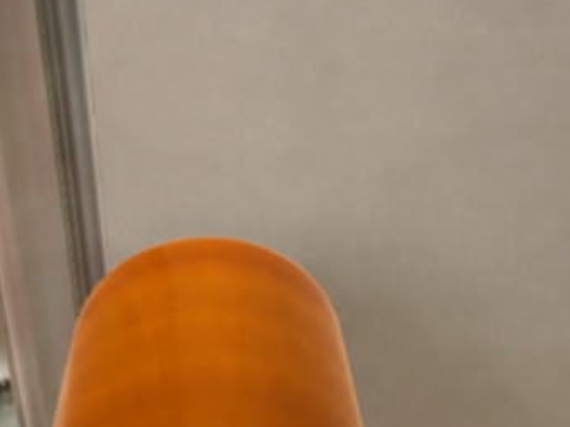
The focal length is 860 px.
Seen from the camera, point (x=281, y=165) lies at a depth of 22.7 cm.
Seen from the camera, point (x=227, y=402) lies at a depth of 12.7 cm.
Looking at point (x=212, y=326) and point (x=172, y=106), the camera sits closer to point (x=212, y=326).
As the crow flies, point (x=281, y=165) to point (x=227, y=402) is 10.8 cm.
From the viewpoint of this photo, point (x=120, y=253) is 23.7 cm away.
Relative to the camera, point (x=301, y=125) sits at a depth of 22.2 cm.
